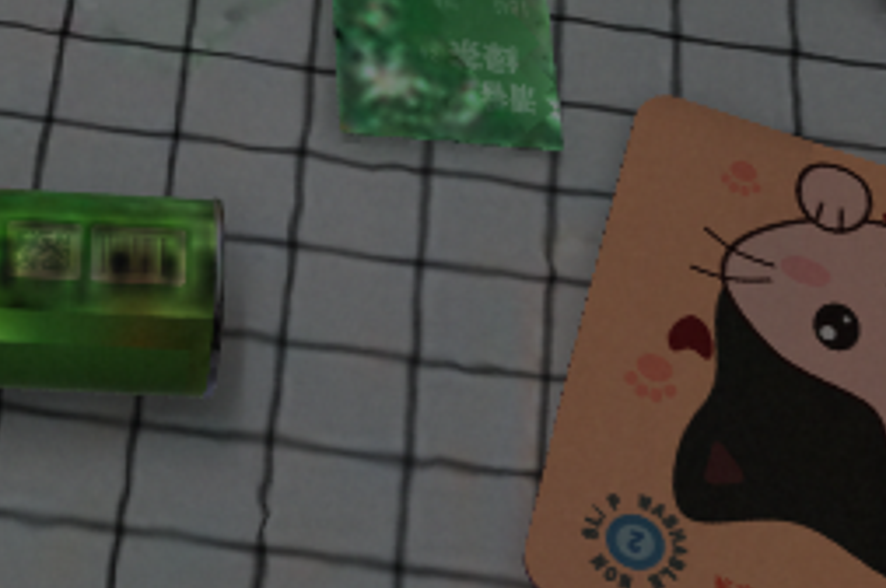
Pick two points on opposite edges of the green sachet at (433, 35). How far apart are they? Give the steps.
Physical span ~ 8.4 cm
Edge pixels: (337, 35), (548, 35)
Span in the image = 548 - 337 = 211 px
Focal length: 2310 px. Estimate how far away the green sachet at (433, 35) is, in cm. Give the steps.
Depth = focal length * physical span / span in the image = 2310 * 8.4 / 211 = 92.0 cm
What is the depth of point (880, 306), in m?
0.855
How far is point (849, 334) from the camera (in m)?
0.847
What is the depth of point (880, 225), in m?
0.873
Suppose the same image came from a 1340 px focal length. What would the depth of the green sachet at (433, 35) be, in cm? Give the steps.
Depth = focal length * physical span / span in the image = 1340 * 8.4 / 211 = 53.3 cm
